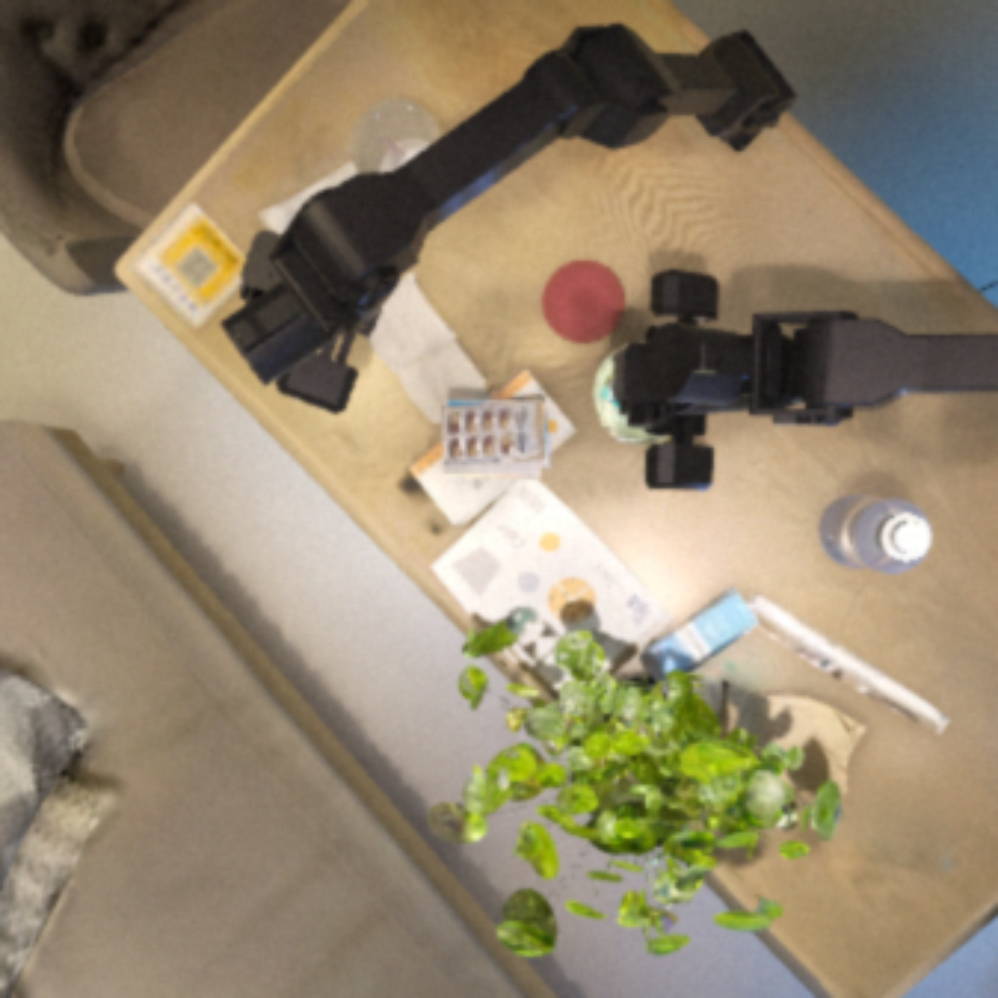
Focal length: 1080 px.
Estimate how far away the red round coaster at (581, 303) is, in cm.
114.5
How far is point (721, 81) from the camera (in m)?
0.953
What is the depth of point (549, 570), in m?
1.180
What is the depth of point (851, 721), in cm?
114.7
